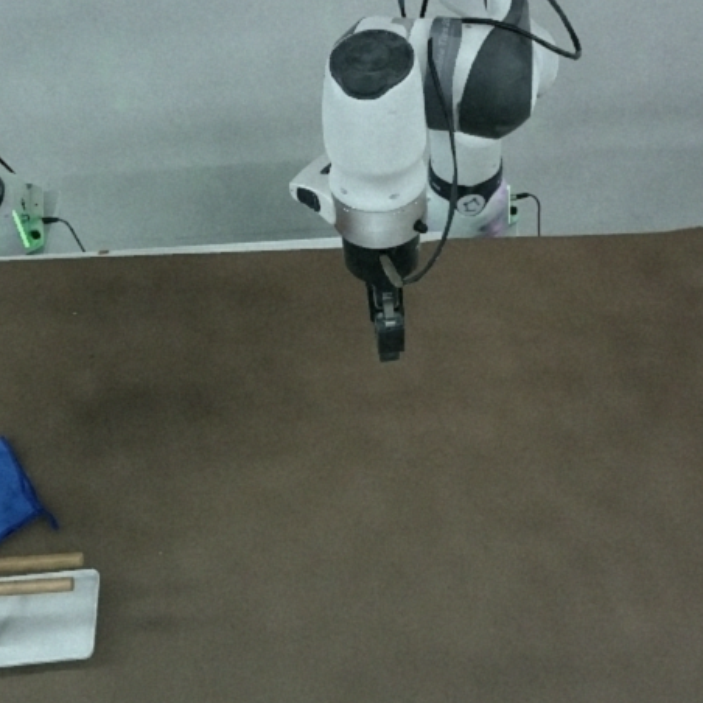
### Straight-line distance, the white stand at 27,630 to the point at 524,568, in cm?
approx. 58 centimeters

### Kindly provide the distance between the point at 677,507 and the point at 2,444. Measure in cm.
approx. 88 centimeters

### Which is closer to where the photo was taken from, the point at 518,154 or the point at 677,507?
the point at 677,507

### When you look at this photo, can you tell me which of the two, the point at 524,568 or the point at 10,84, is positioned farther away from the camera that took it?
the point at 10,84

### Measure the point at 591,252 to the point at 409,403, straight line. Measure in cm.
approx. 39 centimeters

